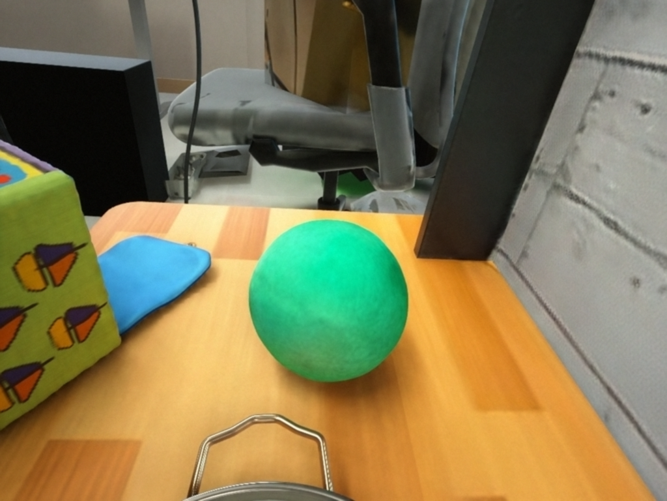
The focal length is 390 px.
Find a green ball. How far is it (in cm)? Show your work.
Pixel: (309, 284)
Edge pixels: (271, 242), (386, 357)
Apparent size = sqrt((386 - 271)**2 + (357 - 242)**2) = 163 px
True size ~ 5.7 cm
Distance = focal length * true size / apparent size = 390 * 5.7 / 163 = 13.6 cm
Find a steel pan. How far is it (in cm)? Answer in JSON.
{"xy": [243, 491], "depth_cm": 9.3}
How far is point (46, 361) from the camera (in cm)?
13.2
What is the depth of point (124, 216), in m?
0.252
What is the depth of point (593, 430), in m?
0.150
